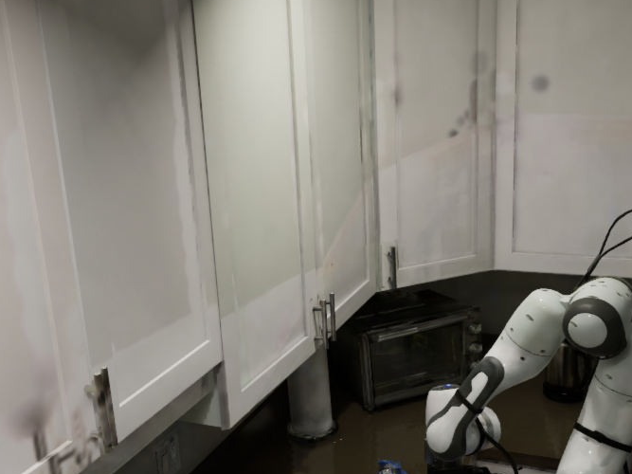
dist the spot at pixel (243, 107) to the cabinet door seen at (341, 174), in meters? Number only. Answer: 0.56
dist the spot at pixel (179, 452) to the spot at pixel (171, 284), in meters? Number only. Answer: 0.80
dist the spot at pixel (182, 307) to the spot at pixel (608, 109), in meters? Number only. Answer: 1.48
